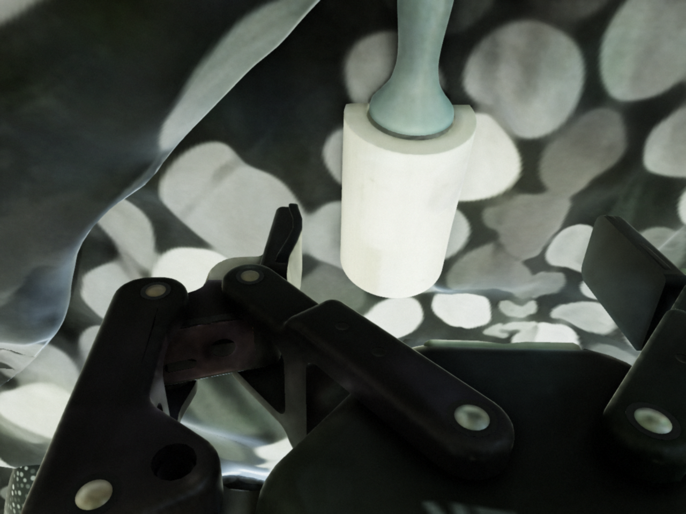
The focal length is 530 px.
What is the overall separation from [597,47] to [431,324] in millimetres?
229

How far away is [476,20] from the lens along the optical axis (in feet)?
0.71

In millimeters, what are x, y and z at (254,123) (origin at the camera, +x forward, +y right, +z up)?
(254, -43, 64)

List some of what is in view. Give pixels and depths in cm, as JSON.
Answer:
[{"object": "cream cylinder", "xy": [385, 254], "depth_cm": 27.4}]

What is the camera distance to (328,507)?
67 millimetres

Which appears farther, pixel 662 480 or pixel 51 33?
pixel 51 33

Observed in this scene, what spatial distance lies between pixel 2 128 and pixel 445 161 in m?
0.17

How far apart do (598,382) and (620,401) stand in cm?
1.3

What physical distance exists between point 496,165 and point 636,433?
0.22 metres

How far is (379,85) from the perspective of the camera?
243 mm

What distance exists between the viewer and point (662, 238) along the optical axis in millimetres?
302

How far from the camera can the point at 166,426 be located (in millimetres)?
75

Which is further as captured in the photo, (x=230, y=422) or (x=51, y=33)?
(x=230, y=422)

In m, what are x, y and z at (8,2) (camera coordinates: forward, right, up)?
(0.158, -0.100, 0.076)

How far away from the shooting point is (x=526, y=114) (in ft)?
0.79

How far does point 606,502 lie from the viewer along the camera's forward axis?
0.07 metres

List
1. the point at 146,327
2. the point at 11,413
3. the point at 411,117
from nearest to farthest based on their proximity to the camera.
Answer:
the point at 146,327, the point at 411,117, the point at 11,413

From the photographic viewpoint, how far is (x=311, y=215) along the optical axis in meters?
0.30
